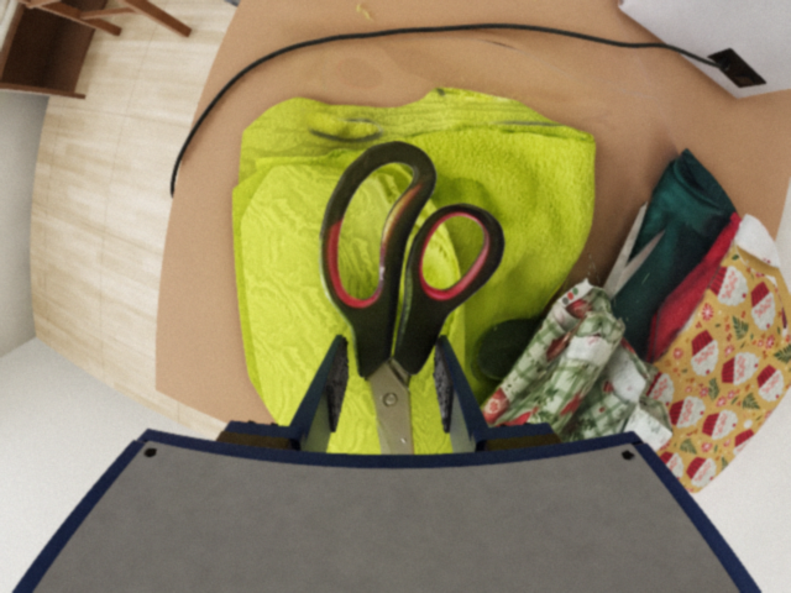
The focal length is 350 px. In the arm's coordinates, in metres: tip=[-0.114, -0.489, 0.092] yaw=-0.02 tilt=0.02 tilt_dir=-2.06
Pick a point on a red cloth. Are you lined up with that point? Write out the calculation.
Red cloth: pixel (671, 316)
Where the gripper would land: (392, 326)
Error right in the image ≈ 0.229 m
Error up in the image ≈ 0.005 m
Image right, in the arm's axes = (cos(yaw), sin(yaw)) = (cos(-0.02), sin(-0.02)) = (1.000, -0.020)
Image up, in the arm's axes = (-sin(yaw), cos(yaw)) = (0.020, 1.000)
Move = error right * image right + error up * image up = 0.229 * (1.000, -0.020) + 0.005 * (0.020, 1.000) = (0.229, 0.000) m
Goal = tip + move = (-0.114, -0.489) + (0.229, 0.000) = (0.115, -0.489) m
Length of the move = sqrt(0.229^2 + 0.000^2) = 0.229 m
Lined up (within 0.02 m)? 0.229 >= 0.02, so no
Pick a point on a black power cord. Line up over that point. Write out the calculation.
Black power cord: pixel (334, 38)
Where the gripper would land: (392, 326)
Error right in the image ≈ -0.044 m
Error up in the image ≈ 0.205 m
Image right, in the arm's axes = (cos(yaw), sin(yaw)) = (cos(-0.02), sin(-0.02)) = (1.000, -0.020)
Image up, in the arm's axes = (-sin(yaw), cos(yaw)) = (0.020, 1.000)
Move = error right * image right + error up * image up = -0.044 * (1.000, -0.020) + 0.205 * (0.020, 1.000) = (-0.040, 0.206) m
Goal = tip + move = (-0.114, -0.489) + (-0.040, 0.206) = (-0.154, -0.283) m
Length of the move = sqrt((-0.040)^2 + 0.206^2) = 0.210 m
Lined up before moving (within 0.02 m)? 0.210 >= 0.02, so no
